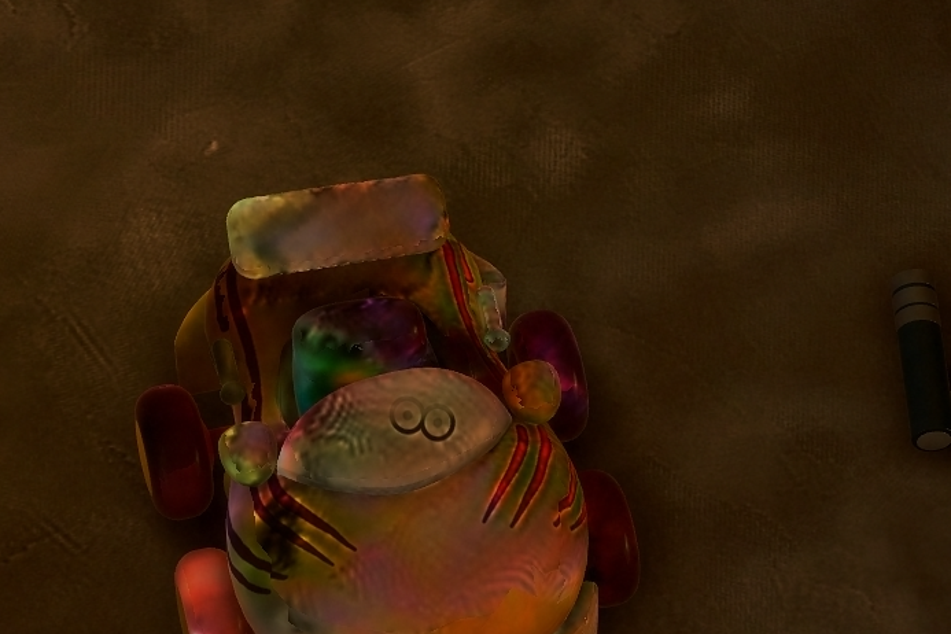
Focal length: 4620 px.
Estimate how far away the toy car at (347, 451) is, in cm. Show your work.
True span ≈ 10.0 cm
Opposite edges: (145, 482), (588, 415)
Apparent span = √((588 − 145)² + (482 − 415)²) = 448 px
Distance = focal length × true span ÷ apparent span = 4620 × 10.0 ÷ 448 = 103.1 cm
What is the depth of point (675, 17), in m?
1.112
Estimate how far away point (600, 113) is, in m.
1.097
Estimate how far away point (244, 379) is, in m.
1.005
